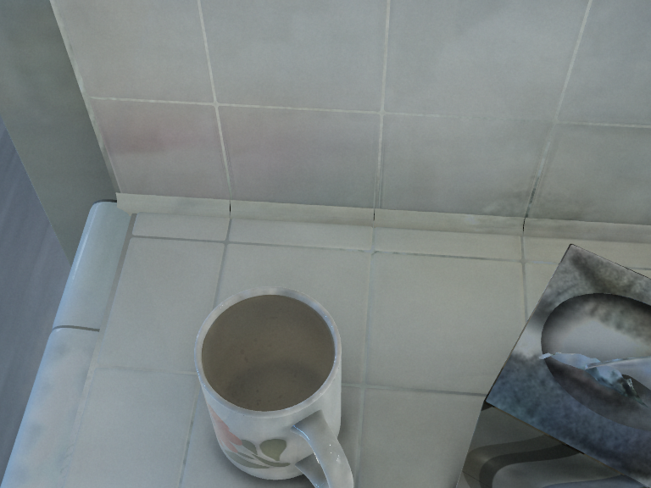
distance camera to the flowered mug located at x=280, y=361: 475 millimetres.
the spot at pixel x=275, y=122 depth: 576 millimetres.
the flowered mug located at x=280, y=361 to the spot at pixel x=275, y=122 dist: 180 millimetres.
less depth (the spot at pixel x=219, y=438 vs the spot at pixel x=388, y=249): The spot at pixel x=219, y=438.
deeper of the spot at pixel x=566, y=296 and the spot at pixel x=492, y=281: The spot at pixel x=492, y=281.
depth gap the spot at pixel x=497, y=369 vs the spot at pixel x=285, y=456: 77 millimetres.
